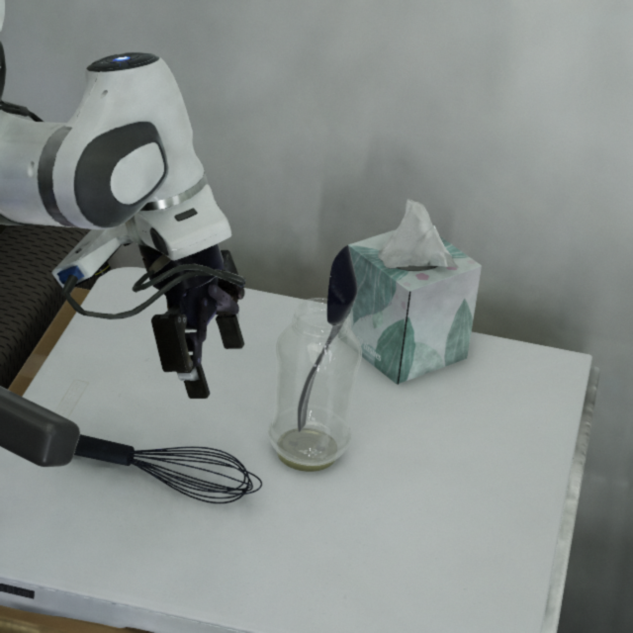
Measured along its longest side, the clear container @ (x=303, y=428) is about 0.6 feet.
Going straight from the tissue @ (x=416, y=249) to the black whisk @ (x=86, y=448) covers 1.5 feet.
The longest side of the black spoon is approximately 0.3 feet.
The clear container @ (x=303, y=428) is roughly 0.3 feet across.
